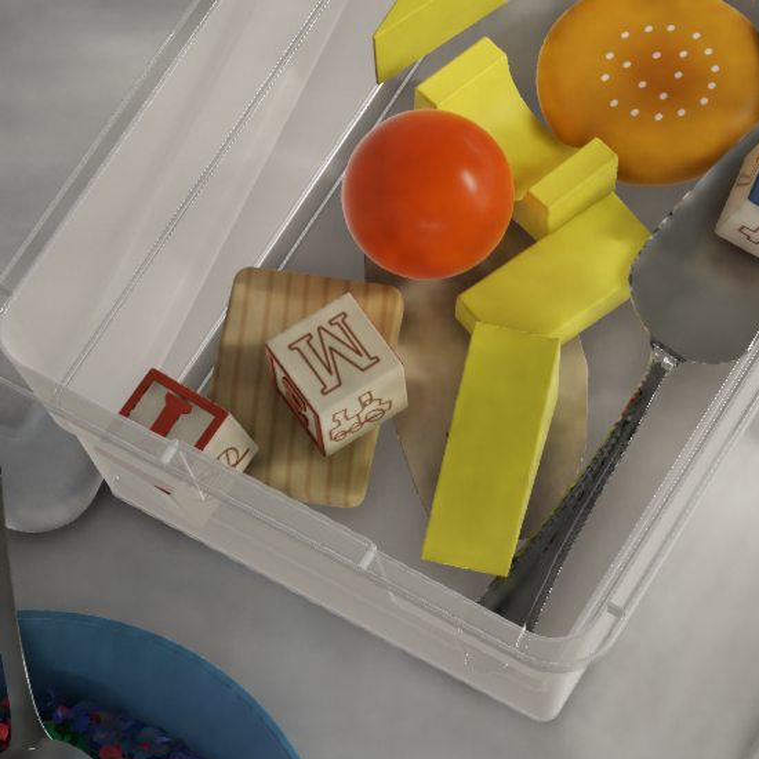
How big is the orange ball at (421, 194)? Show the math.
Real span ≈ 5.1 cm
Edges: (342, 194), (514, 194)
Span in the image = 514 − 342 = 172 px
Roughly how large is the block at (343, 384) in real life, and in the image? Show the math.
Real span ≈ 4.0 cm
Edges: (303, 319), (371, 428)
Span in the image = √((371 − 303)² + (428 − 319)²) = 128 px
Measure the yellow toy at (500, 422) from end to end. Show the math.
Real span ≈ 7.2 cm
Edges: (467, 568), (522, 331)
Span in the image = √((522 − 467)² + (568 − 331)²) = 243 px
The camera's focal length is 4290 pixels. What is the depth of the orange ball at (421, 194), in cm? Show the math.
Depth = focal length × real span / span in the image = 4290 × 5.1 / 172 = 127.2 cm
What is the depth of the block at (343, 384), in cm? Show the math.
Depth = focal length × real span / span in the image = 4290 × 4.0 / 128 = 134.1 cm
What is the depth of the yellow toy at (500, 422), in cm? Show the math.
Depth = focal length × real span / span in the image = 4290 × 7.2 / 243 = 127.1 cm
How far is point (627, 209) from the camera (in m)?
1.302
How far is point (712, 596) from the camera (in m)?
1.266
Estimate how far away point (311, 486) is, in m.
1.266
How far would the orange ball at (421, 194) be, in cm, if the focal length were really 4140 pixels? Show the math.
Depth = focal length × real span / span in the image = 4140 × 5.1 / 172 = 122.8 cm
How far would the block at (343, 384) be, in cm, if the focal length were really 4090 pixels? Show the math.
Depth = focal length × real span / span in the image = 4090 × 4.0 / 128 = 127.8 cm
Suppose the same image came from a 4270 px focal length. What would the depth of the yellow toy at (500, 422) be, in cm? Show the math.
Depth = focal length × real span / span in the image = 4270 × 7.2 / 243 = 126.5 cm
